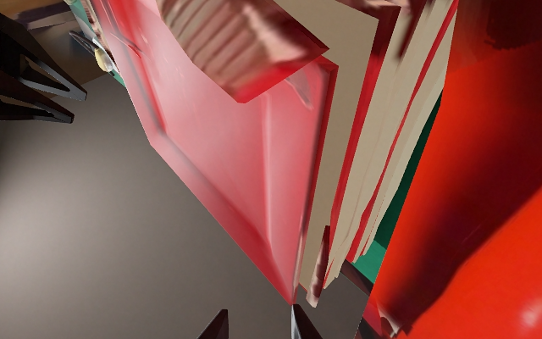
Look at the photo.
1. Depth to pixel (254,228), please. I need it in cm. Answer in JSON.
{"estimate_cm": 28.4}
2. Depth to the stacked square sheet at (380,46), please. I need it in cm. Answer in JSON.
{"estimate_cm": 9.6}
3. Depth to pixel (136,16), please. I need it in cm. Answer in JSON.
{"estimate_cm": 22.7}
4. Depth to pixel (317,152), please. I need it in cm. Answer in JSON.
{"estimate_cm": 12.0}
5. Depth to pixel (251,30), please. I need it in cm. Answer in JSON.
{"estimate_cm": 10.0}
6. Depth to pixel (417,130), please. I need it in cm. Answer in JSON.
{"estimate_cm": 18.0}
7. Could you check if pixel (164,58) is closer to the camera than 30 cm? Answer in JSON.
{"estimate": true}
8. What's the camera's distance to pixel (193,141) (cm)? Answer in JSON.
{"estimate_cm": 29.1}
